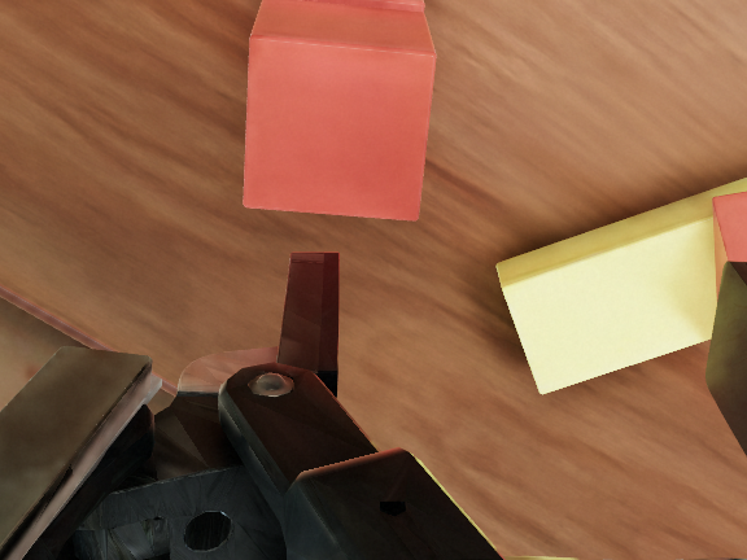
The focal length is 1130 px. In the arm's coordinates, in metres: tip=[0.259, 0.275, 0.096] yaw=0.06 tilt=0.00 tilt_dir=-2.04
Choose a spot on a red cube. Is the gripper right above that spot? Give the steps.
Red cube: pixel (355, 66)
Where the gripper would land: (474, 143)
Error right in the image ≈ -0.027 m
Error up in the image ≈ 0.032 m
Image right, in the arm's axes = (cos(yaw), sin(yaw)) = (cos(0.06), sin(0.06)) = (0.998, 0.060)
Image up, in the arm's axes = (-sin(yaw), cos(yaw)) = (-0.060, 0.998)
Move = error right × image right + error up × image up = -0.027 × (0.998, 0.060) + 0.032 × (-0.060, 0.998) = (-0.029, 0.030) m
Target = tip + move = (0.259, 0.275) + (-0.029, 0.030) = (0.230, 0.305) m
Distance to move = √((-0.029)² + 0.030²) = 0.042 m
Lined up (within 0.02 m)? 0.042 ≥ 0.02, so no
